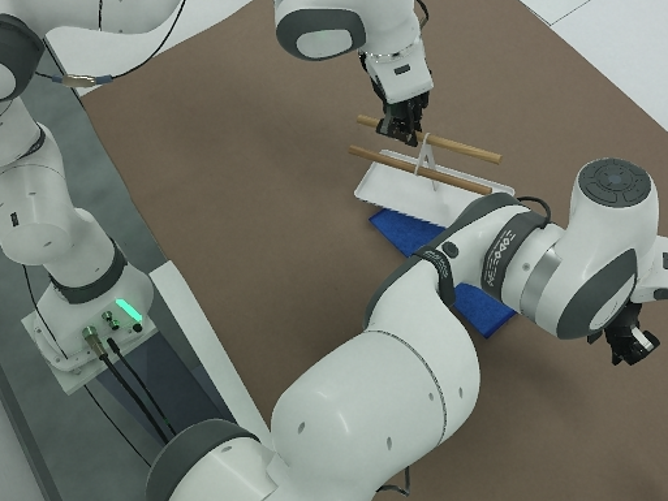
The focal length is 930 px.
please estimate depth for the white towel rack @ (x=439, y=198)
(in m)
1.49 m.
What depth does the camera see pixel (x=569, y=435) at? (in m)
1.27 m.
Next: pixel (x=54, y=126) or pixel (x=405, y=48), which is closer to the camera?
Pixel (x=405, y=48).
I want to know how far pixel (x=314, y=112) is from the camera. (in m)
1.70 m.
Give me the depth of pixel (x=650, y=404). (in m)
1.27 m.
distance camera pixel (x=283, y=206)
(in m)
1.60 m.
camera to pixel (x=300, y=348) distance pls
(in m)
1.44 m.
